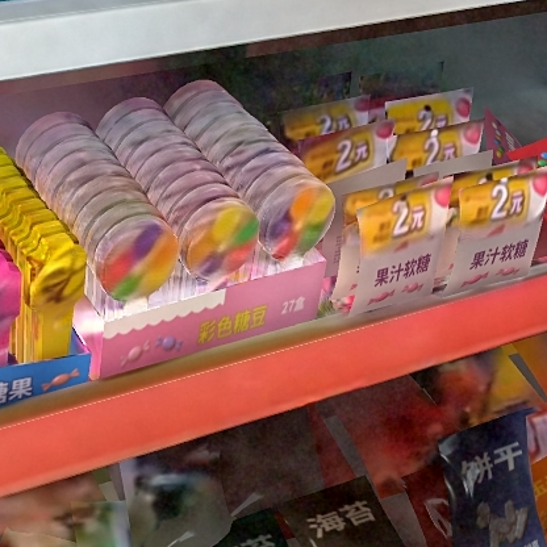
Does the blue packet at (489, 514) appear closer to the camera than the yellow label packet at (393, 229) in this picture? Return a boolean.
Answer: False
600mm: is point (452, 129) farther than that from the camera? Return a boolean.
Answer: True
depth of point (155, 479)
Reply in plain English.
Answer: I'd estimate 1317mm.
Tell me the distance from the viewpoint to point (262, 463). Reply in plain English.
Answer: That's 1359mm.
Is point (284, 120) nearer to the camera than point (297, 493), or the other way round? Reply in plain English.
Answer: The nearer one is point (284, 120).
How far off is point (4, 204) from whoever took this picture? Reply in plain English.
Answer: That's 930mm.
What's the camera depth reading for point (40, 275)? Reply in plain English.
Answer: Depth: 900mm.
